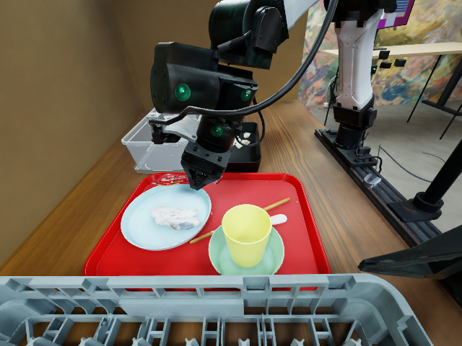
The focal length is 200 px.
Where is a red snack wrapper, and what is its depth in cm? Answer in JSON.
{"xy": [172, 179], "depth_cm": 39.4}
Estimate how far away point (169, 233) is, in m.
0.404
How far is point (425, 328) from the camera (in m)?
0.269
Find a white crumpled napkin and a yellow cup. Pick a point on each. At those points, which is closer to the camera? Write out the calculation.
White crumpled napkin: pixel (187, 222), depth ≈ 40.5 cm
Yellow cup: pixel (239, 221), depth ≈ 35.5 cm
Comparison: 35.5 < 40.5
Closer: yellow cup
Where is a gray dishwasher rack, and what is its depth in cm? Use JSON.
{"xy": [392, 326], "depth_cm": 21.3}
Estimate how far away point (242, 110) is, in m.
0.142
